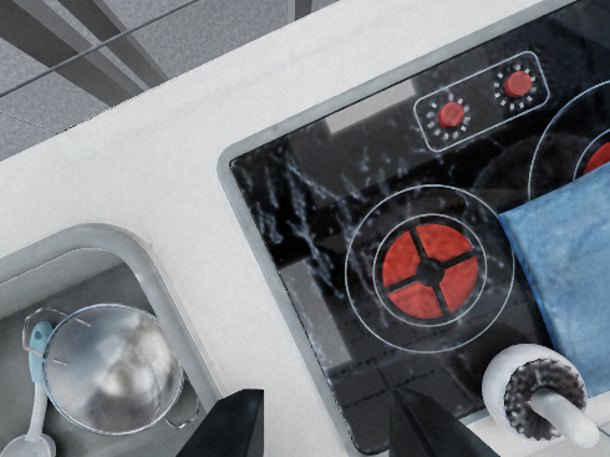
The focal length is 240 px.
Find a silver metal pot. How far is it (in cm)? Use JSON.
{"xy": [85, 359], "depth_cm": 18.8}
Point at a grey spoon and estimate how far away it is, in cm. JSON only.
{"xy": [40, 450], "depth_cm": 20.1}
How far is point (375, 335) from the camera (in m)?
0.133
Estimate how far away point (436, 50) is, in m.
0.123
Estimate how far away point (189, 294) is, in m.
0.134
